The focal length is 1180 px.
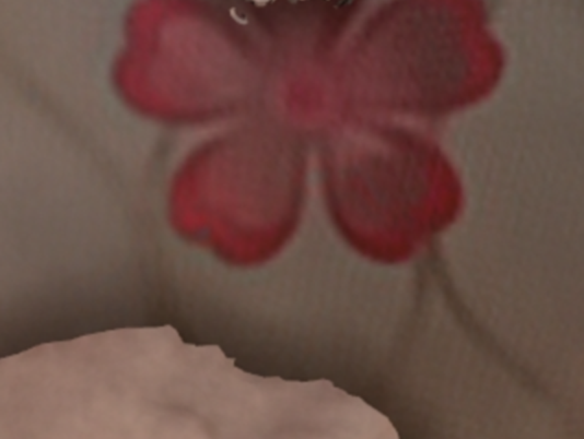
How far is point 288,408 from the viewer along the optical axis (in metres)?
0.231

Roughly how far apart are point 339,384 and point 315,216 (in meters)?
0.038

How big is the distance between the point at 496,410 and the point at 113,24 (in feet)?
0.386

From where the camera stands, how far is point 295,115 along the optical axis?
9.79 inches

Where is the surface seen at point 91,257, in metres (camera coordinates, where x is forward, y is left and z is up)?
(0.254, 0.043, -0.008)

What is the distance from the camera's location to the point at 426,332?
0.259 metres

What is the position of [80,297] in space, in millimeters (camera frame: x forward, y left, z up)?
(256, 46, -17)

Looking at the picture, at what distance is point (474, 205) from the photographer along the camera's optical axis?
0.830 ft

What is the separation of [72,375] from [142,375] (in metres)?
0.013

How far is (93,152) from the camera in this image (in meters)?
0.250

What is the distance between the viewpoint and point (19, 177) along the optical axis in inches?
9.86

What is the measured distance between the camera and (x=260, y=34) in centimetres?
24.5

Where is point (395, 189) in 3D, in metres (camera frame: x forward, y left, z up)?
(0.252, -0.022, 0.006)

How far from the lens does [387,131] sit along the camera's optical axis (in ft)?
0.819

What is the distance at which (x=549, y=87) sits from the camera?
248mm
